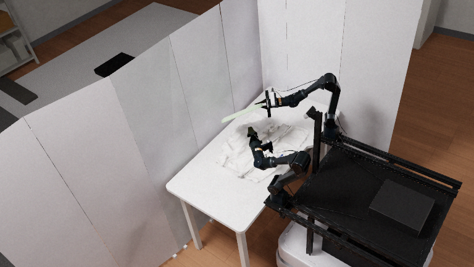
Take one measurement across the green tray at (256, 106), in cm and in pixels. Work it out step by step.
Physical size ~ 24.9 cm
Edges: (221, 121), (262, 104)
Size in pixels = sqrt((262 - 221)**2 + (121 - 104)**2) = 44 px
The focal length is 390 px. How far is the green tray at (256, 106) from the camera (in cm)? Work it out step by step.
Depth = focal length * physical size / size in pixels = 390 * 24.9 / 44 = 220.7 cm
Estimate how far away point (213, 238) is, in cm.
297.2
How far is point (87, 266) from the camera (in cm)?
226.9
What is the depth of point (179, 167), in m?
2.51
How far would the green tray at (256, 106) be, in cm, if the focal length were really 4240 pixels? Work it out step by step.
Depth = focal length * physical size / size in pixels = 4240 * 24.9 / 44 = 2399.5 cm
